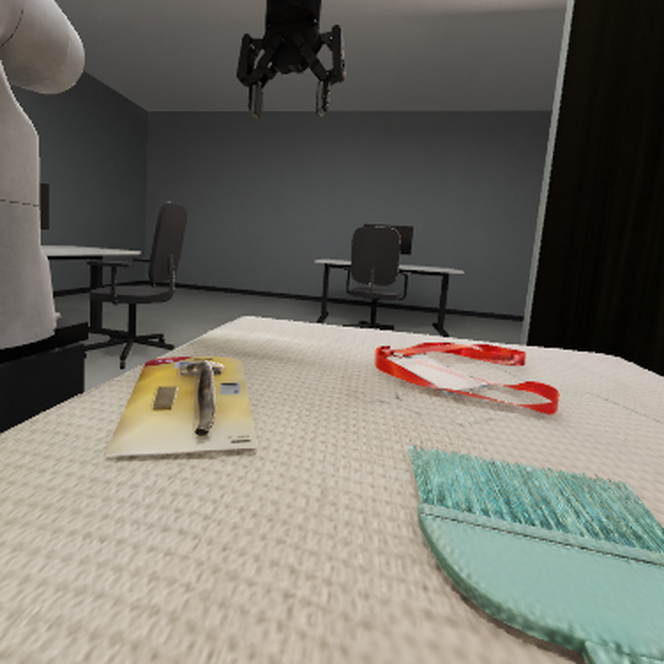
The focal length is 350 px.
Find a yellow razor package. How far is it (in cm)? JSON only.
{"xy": [202, 398], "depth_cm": 26.1}
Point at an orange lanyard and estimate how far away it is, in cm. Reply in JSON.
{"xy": [444, 373], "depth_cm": 38.1}
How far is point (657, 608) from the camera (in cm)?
13.0
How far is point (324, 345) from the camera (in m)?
0.48
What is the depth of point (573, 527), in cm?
16.9
